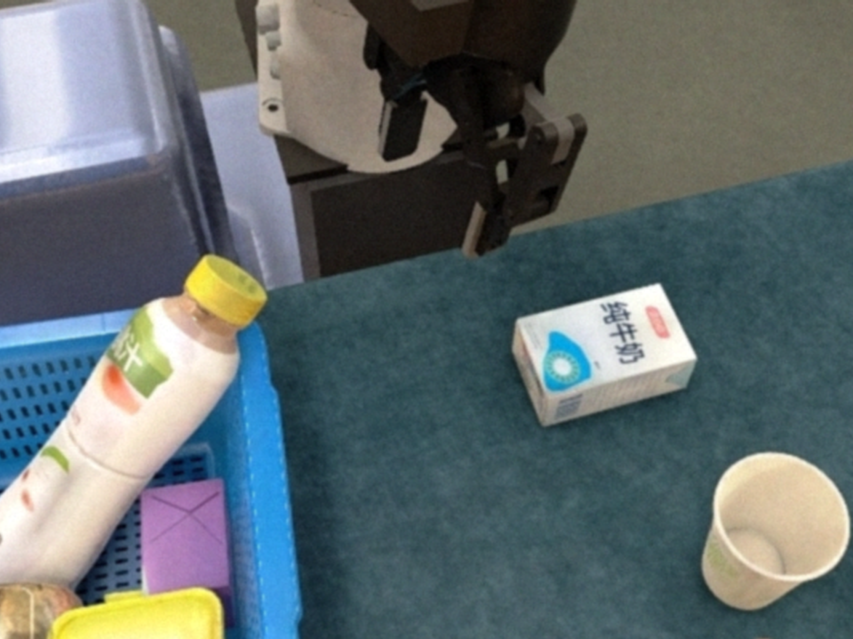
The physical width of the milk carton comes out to 7 centimeters.
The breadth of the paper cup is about 10 centimeters.
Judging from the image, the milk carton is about 11 centimeters long.
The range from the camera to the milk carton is 73 centimeters.
